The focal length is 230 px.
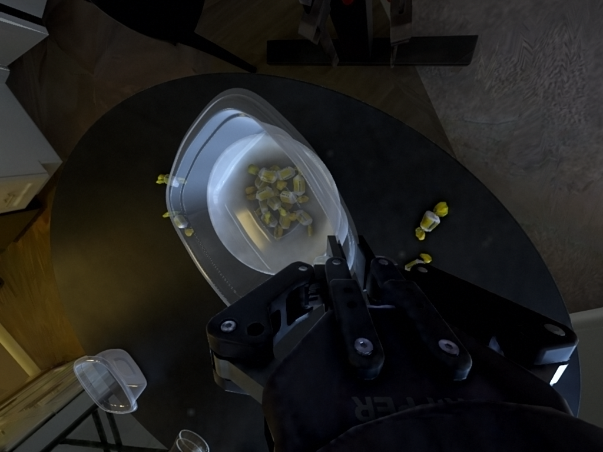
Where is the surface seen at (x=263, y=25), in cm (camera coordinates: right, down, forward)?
(-15.1, -80.0, 93.4)

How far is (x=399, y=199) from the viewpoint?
0.957 ft

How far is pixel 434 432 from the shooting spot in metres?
0.034

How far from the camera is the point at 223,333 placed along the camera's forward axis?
0.258ft

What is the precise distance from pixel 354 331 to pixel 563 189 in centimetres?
118.0

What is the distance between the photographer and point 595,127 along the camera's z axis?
0.749 m

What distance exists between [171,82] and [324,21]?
22.6 cm

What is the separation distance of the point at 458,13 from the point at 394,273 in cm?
106.6

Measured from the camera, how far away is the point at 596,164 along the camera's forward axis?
0.775 m

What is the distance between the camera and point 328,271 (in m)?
0.116

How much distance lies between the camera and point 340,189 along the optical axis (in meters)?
0.309

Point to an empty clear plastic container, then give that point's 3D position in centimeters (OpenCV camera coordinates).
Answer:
(119, 381), at (-42.5, 36.3, 54.9)

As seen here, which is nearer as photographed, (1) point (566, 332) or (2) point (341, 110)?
(1) point (566, 332)

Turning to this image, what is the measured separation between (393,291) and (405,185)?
0.729ft

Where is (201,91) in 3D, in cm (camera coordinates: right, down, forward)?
(-13.7, -18.4, 32.1)

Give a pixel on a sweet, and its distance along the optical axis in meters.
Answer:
(441, 209), 0.273 meters

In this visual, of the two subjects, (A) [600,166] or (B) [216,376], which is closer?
(B) [216,376]

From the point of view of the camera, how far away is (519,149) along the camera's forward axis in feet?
2.697

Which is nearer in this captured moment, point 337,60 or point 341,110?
point 341,110
